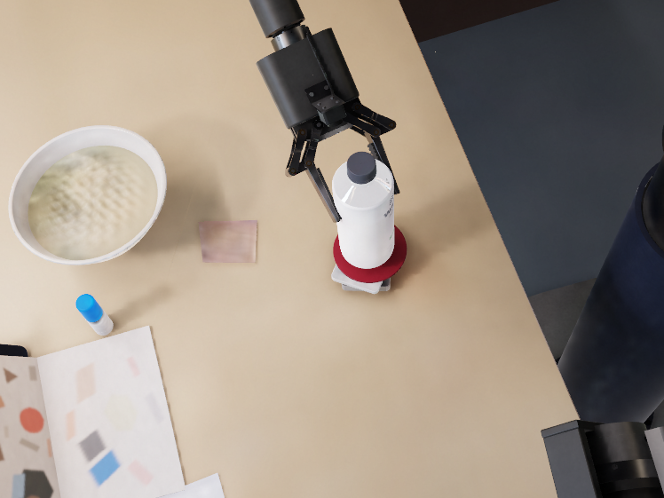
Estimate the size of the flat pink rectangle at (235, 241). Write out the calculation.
Real span ≈ 7.4 cm
Edges: (200, 241), (255, 241)
Span in the image = 255 − 200 = 55 px
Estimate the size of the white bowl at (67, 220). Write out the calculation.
Real span ≈ 20.7 cm
Edges: (9, 195), (166, 195)
Span in the image = 166 − 9 = 157 px
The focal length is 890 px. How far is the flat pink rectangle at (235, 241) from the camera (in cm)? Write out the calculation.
Distance from the camera = focal length × real span ÷ span in the image = 890 × 7.4 ÷ 55 = 119.7 cm
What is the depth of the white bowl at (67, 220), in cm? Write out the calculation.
Distance from the camera = focal length × real span ÷ span in the image = 890 × 20.7 ÷ 157 = 117.3 cm
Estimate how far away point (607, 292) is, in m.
1.213
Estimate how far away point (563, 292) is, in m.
1.815
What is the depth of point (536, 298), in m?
1.817
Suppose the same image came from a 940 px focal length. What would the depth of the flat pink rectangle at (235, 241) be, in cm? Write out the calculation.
Distance from the camera = focal length × real span ÷ span in the image = 940 × 7.4 ÷ 55 = 126.5 cm
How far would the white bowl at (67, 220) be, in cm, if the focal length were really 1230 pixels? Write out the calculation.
Distance from the camera = focal length × real span ÷ span in the image = 1230 × 20.7 ÷ 157 = 162.2 cm
